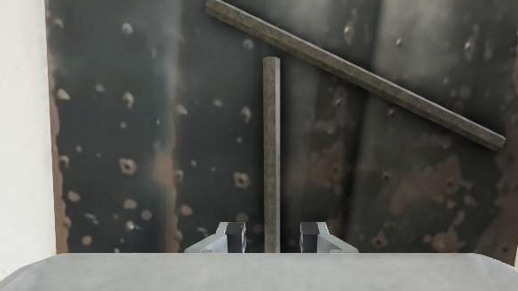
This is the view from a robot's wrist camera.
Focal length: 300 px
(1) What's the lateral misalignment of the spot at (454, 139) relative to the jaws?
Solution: 116 millimeters to the right
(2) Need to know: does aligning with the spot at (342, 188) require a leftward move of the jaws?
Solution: no
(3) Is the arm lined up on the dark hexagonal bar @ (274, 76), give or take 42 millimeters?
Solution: no
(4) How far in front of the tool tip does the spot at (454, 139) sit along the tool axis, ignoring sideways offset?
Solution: 26 millimeters
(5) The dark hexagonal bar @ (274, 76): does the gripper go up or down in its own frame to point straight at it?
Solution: up
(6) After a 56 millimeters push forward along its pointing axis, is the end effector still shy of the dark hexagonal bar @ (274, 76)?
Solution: no
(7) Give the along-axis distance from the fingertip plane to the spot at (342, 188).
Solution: 21 millimeters
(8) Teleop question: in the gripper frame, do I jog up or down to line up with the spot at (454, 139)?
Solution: up
